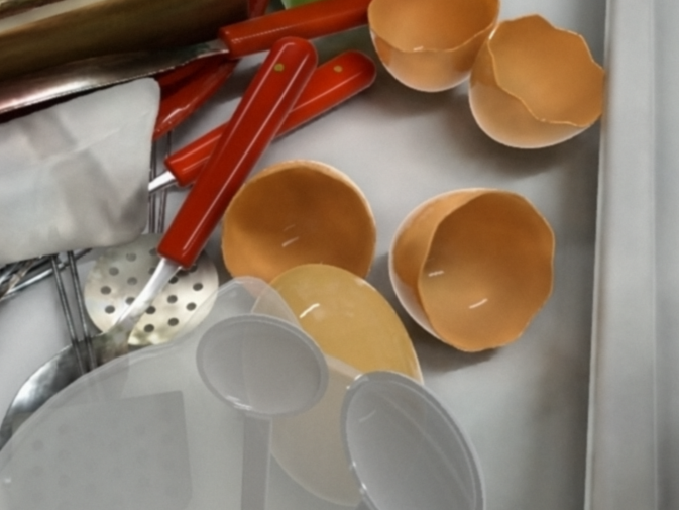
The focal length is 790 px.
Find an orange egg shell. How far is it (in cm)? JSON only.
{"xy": [469, 284], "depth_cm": 24.0}
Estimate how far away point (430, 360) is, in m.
0.229
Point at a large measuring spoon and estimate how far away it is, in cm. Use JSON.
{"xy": [432, 470], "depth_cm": 12.3}
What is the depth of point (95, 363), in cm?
22.7
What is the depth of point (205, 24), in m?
0.281
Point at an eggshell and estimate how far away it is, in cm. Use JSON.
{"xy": [439, 4], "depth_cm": 29.3}
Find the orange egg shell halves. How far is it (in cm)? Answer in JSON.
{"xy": [540, 67], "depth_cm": 27.6}
